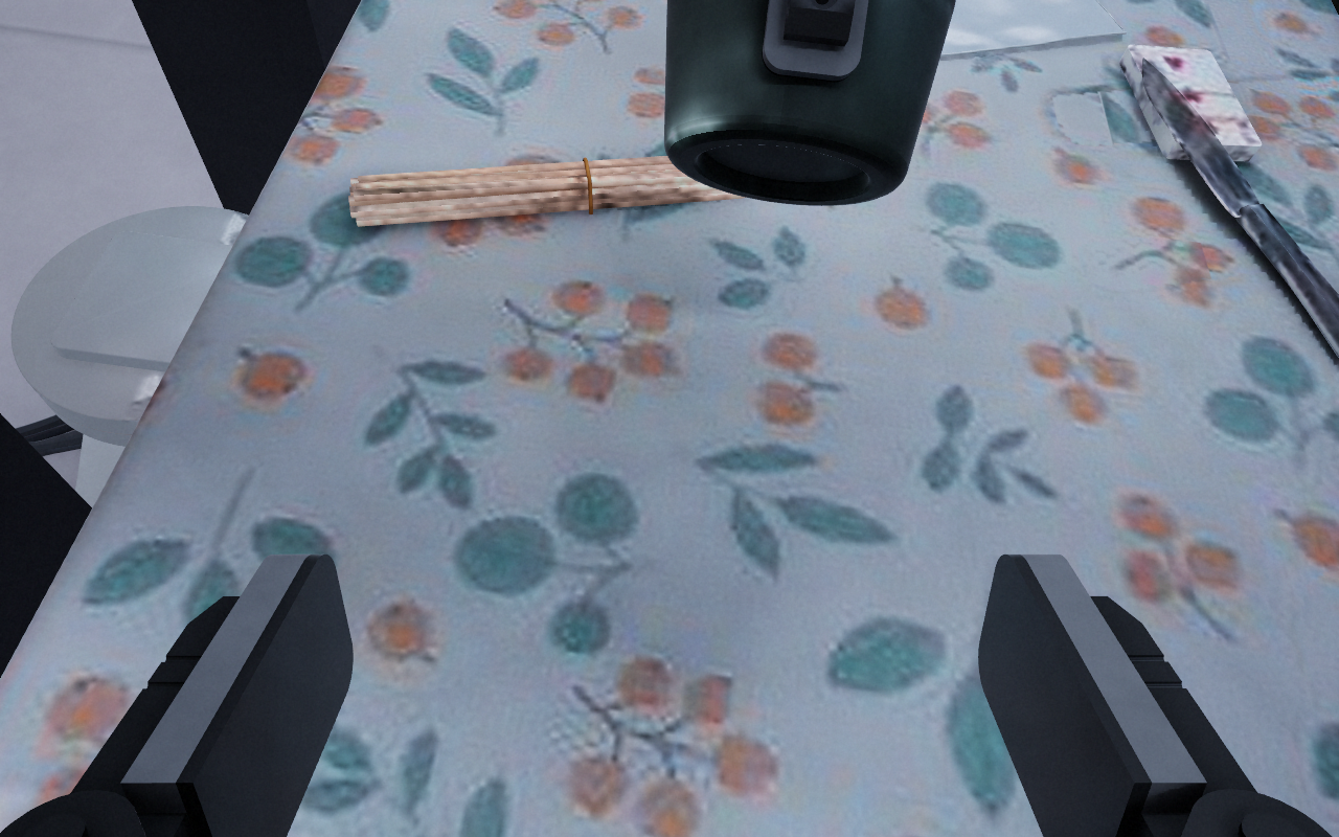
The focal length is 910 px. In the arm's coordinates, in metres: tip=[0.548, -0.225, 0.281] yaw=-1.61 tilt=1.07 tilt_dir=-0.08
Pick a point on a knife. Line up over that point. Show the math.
Knife: at (1278, 247)
Spot straight below the gripper: (617, 818)
Offset right in the image ≈ 0.306 m
Offset up in the image ≈ 0.256 m
Image right, in the arm's axes = (cos(yaw), sin(yaw)) = (cos(-1.61), sin(-1.61)) = (-0.039, -0.999)
Image up, in the arm's axes = (-sin(yaw), cos(yaw)) = (0.999, -0.039)
Move = offset right × image right + offset up × image up = 0.306 × (-0.039, -0.999) + 0.256 × (0.999, -0.039) = (0.244, -0.316) m
New position = tip + move = (0.548, -0.225) + (0.244, -0.316) = (0.792, -0.541) m
Distance to move = √(0.244² + (-0.316)²) = 0.399 m
Lined up already (within 0.02 m)? 0.399 ≥ 0.02, so no
